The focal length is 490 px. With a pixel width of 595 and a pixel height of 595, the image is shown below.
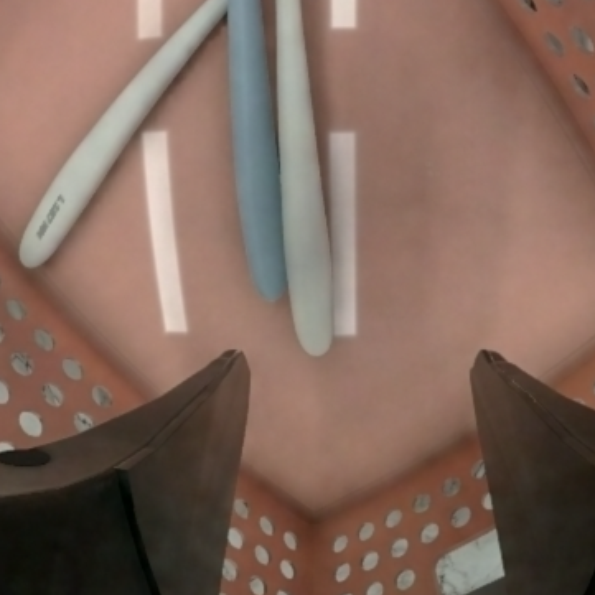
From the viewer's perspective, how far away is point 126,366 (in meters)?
0.192

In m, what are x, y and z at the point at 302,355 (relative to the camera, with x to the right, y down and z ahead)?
(0.002, 0.022, 0.184)

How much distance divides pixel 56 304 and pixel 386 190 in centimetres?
13.4

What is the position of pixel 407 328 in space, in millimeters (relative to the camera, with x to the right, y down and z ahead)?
(40, 12, 177)

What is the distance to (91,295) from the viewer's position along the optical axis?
0.180 m

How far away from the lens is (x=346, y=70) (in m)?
0.138

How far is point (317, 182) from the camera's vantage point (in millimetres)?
143

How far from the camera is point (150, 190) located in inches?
6.28

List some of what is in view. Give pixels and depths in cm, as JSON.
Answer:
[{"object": "white toothbrush", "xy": [315, 304], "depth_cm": 16.2}]

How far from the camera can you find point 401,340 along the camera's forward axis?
7.04 inches

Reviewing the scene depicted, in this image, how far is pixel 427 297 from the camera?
0.170 metres

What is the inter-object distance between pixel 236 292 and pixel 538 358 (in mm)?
121

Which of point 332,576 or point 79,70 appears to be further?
point 332,576

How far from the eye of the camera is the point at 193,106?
5.75 inches

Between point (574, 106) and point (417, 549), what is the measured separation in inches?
6.79

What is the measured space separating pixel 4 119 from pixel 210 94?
0.083 meters

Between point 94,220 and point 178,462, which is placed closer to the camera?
point 178,462

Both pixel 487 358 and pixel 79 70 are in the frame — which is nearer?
pixel 487 358
